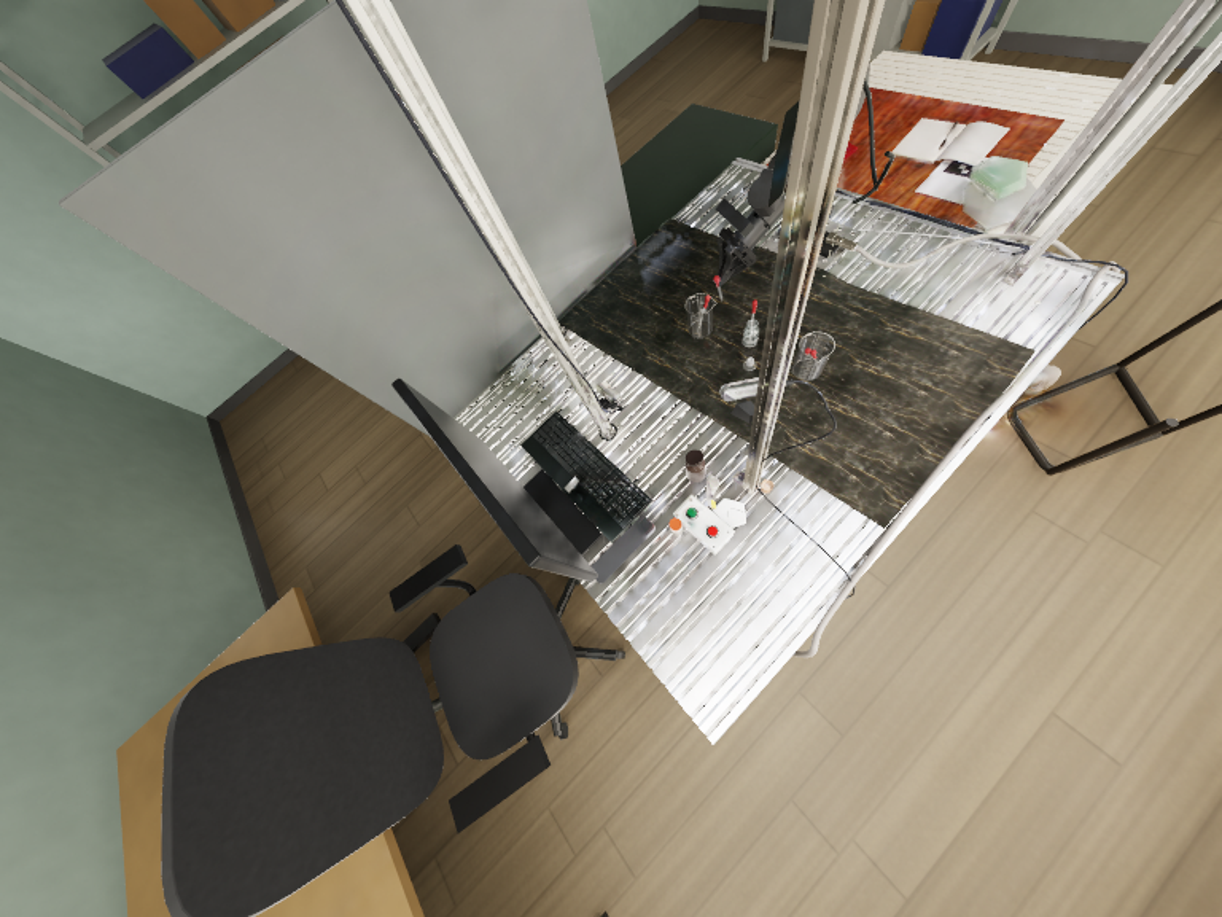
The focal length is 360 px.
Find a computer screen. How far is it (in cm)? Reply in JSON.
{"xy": [570, 535], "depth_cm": 101.4}
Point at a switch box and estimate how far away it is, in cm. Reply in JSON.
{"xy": [702, 524], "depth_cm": 88.4}
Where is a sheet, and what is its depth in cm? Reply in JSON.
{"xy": [945, 174], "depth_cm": 127.2}
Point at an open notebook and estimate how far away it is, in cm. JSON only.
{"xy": [971, 140], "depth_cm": 128.2}
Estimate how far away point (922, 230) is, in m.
1.12
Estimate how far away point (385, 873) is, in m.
0.84
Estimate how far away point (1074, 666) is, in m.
1.21
